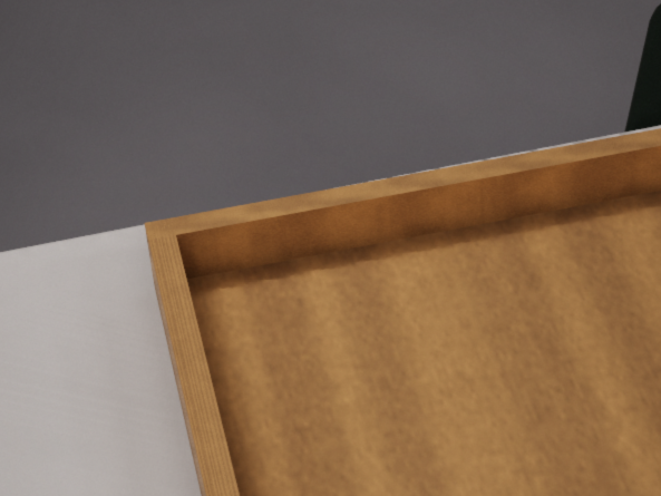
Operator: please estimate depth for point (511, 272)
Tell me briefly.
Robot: 56.6 centimetres from the camera.
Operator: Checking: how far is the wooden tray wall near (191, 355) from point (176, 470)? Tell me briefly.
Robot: Best guess: 3.1 centimetres.
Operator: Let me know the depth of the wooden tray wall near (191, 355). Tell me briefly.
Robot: It's roughly 52.3 centimetres from the lens.
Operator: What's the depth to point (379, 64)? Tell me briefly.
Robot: Roughly 201.5 centimetres from the viewpoint.
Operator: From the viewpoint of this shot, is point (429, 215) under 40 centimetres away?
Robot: No
